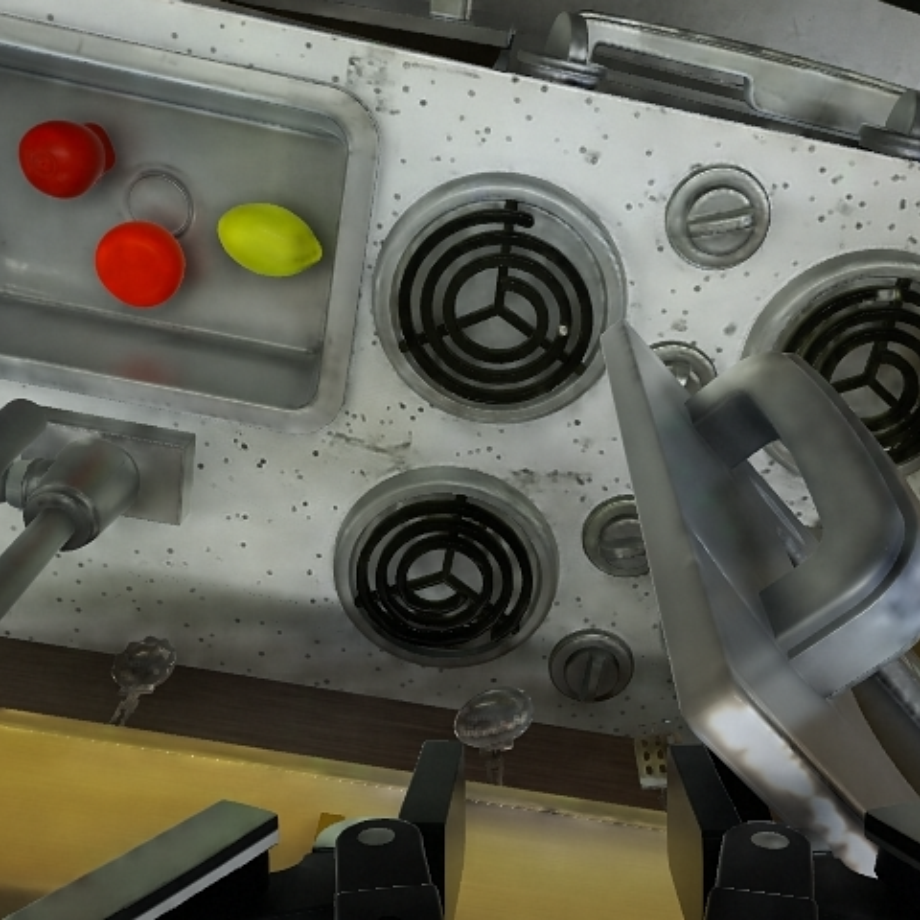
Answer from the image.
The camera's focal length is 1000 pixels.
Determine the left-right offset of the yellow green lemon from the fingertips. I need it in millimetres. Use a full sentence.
The TCP must translate sideways to align with the yellow green lemon, by 147 mm to the left.
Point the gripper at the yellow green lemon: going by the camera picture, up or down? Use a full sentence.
To aim directly at the yellow green lemon, the end effector must shift, in its own camera frame, up.
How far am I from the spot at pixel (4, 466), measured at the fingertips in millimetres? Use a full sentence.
From the end effector fingertips to the spot at pixel (4, 466) it is 316 mm.
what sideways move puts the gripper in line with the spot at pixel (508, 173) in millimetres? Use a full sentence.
Measured sideways from the fingers, the position of the spot at pixel (508, 173) is 16 mm to the left.
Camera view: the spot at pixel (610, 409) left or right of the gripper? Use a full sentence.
To grasp the spot at pixel (610, 409), the jaws have to slide right.
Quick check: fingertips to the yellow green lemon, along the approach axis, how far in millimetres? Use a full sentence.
The approach depth from the fingertips to the yellow green lemon is about 385 mm.
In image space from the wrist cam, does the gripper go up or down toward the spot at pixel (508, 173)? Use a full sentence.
Per the wrist feed, pointing the jaws at the spot at pixel (508, 173) needs a move up.
